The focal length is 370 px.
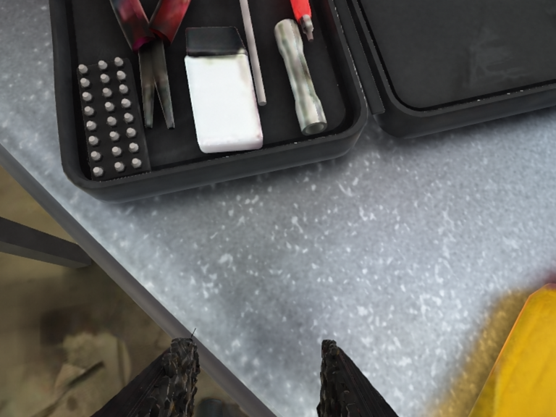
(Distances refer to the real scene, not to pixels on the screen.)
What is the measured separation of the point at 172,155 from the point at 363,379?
0.173 meters

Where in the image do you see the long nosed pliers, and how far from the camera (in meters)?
(142, 33), 0.218 meters

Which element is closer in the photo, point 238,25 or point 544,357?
point 544,357

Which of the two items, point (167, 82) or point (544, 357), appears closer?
point (544, 357)

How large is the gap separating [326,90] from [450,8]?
0.106 metres

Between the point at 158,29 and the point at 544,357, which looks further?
the point at 158,29

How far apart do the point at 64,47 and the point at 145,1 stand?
59 millimetres

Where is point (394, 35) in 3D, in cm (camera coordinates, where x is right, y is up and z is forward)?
(7.5, 11.2, 24.2)

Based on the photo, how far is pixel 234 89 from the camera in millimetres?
213

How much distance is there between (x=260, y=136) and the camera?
8.10 inches

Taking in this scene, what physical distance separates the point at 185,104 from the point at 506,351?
0.736ft

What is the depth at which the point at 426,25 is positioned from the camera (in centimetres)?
24.4

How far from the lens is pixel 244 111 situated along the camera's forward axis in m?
0.209

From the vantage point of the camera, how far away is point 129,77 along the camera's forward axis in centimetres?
22.1

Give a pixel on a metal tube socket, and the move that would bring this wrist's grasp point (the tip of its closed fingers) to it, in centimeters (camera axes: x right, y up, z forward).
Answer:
(293,61), offset (1.4, 12.6, 12.3)

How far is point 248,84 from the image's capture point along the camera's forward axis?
21.4cm

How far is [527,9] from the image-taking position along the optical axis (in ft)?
0.821

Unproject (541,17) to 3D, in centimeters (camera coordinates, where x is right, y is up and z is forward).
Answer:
(17.6, 12.8, 24.9)

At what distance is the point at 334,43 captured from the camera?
0.239 m
